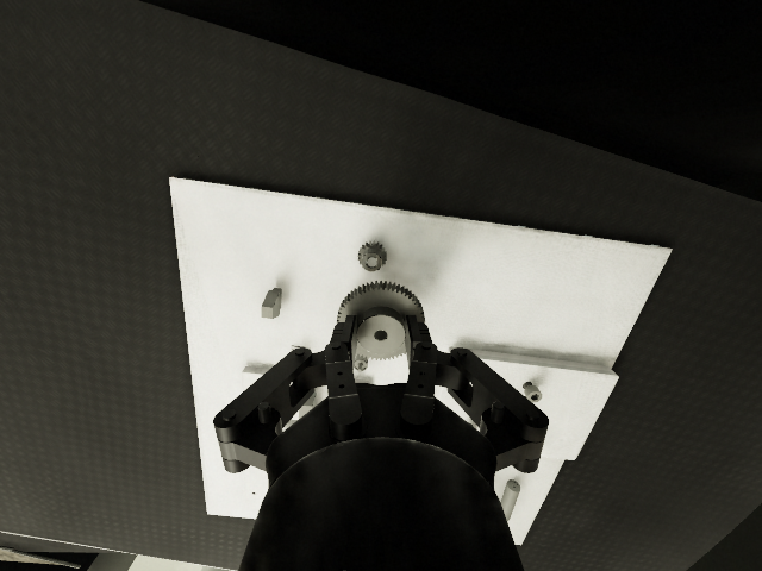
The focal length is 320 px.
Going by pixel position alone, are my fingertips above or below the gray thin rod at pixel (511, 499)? above
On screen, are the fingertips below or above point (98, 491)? above
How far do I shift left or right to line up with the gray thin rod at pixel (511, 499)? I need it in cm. 14.0 cm to the right
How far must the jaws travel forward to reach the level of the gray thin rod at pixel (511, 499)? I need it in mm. 47 mm
